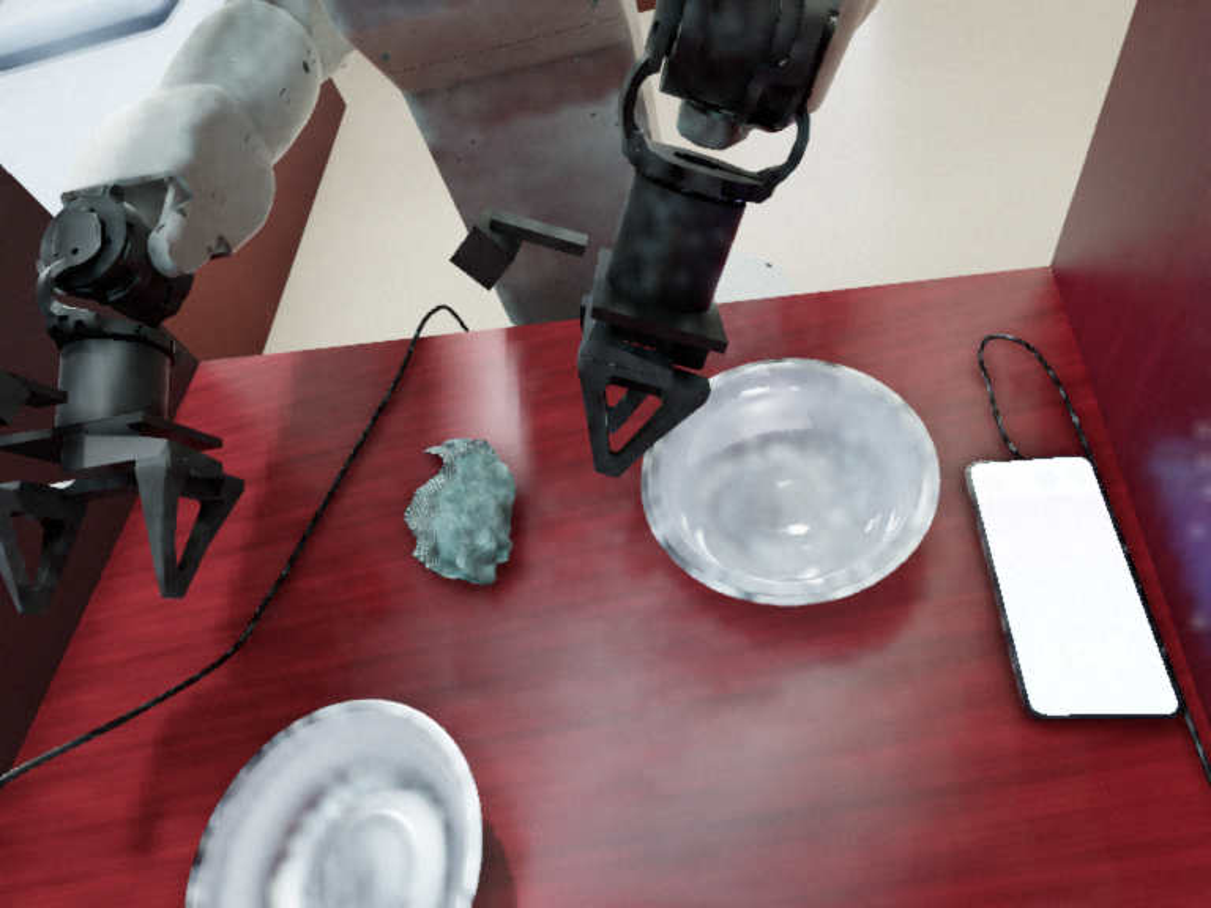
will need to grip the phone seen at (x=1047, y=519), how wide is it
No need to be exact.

3 in

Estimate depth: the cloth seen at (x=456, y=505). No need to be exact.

22 in

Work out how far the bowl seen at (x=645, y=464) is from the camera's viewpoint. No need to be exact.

20 in

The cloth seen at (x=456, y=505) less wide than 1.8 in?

no

